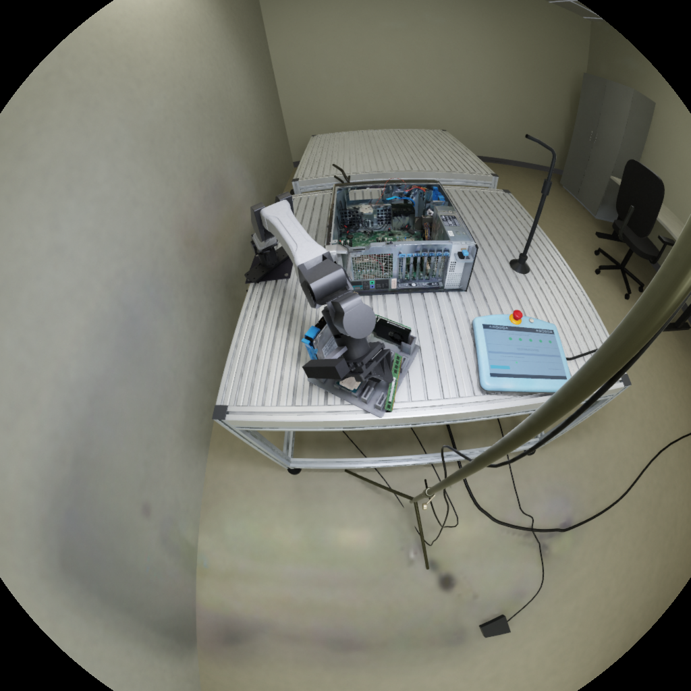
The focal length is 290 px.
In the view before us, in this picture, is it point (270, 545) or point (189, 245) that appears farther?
point (189, 245)

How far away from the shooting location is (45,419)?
0.468 metres

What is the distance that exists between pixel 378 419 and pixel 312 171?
1512 mm

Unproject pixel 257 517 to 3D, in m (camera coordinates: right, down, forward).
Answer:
(-0.421, 0.821, 1.157)

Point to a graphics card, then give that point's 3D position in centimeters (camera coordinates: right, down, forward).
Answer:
[397,329], at (12.2, -3.7, 66.9)

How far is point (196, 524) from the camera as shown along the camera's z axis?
1.111m

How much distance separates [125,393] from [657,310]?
1.236 m

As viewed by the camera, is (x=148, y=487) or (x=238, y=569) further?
(x=238, y=569)

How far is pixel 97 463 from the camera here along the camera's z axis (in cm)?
63.8

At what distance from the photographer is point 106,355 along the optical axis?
755mm

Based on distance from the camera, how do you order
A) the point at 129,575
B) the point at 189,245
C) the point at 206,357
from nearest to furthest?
the point at 129,575, the point at 189,245, the point at 206,357

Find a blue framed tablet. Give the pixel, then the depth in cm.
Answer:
(538,366), 59.9 cm

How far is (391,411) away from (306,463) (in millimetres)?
693

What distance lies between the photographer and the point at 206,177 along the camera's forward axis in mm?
1378

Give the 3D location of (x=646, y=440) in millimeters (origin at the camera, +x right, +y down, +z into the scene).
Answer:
(1906, 604, 1013)

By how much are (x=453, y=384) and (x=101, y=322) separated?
1.113 metres

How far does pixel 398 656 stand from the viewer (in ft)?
2.310

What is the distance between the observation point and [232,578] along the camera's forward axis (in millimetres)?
973

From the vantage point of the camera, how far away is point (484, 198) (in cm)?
116.8
